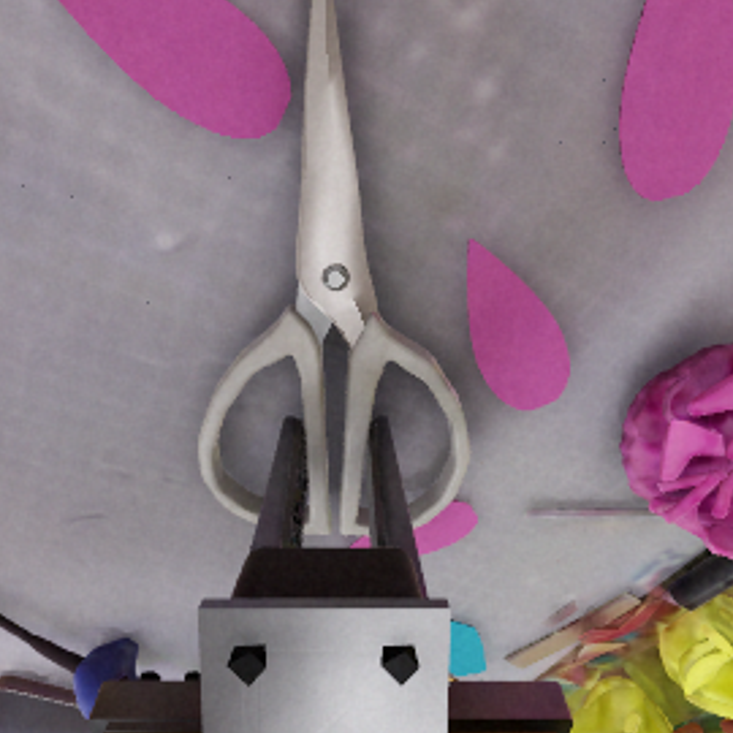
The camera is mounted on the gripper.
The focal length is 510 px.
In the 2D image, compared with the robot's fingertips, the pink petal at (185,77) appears higher.
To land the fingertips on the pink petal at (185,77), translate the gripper 3.4 centimeters to the left, 10.6 centimeters up and 0.6 centimeters forward.
